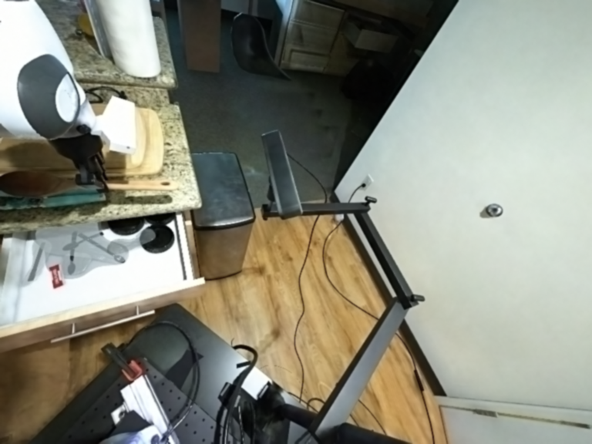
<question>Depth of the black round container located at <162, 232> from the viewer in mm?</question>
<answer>Roughly 758mm from the viewpoint.</answer>
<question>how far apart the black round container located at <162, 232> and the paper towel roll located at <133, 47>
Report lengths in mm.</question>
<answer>Somewhere around 578mm.</answer>
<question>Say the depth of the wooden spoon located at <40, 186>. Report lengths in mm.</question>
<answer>About 500mm from the camera.</answer>
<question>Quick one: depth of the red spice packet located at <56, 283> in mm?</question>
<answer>Around 607mm.</answer>
